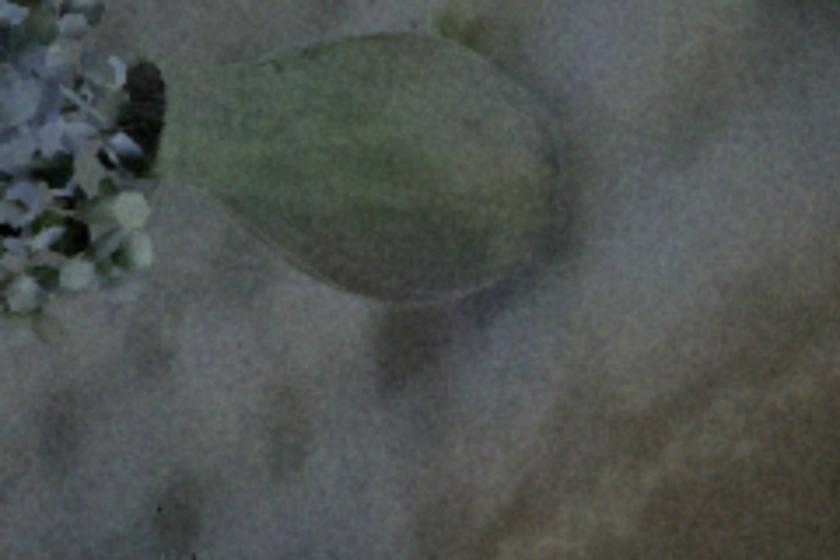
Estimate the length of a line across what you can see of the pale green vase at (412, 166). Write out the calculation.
Physical size ≈ 11.6 cm
Edge pixels: (191, 188), (555, 153)
Size in the image = √((555 − 191)² + (188 − 153)²) = 366 px
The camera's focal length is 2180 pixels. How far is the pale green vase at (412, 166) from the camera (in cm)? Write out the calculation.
Distance from the camera = focal length × physical size / size in the image = 2180 × 11.6 / 366 = 69.1 cm
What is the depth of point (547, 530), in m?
0.659
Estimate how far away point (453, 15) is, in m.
0.747
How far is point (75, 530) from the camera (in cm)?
88.5
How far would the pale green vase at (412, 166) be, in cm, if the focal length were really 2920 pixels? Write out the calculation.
Distance from the camera = focal length × physical size / size in the image = 2920 × 11.6 / 366 = 92.5 cm
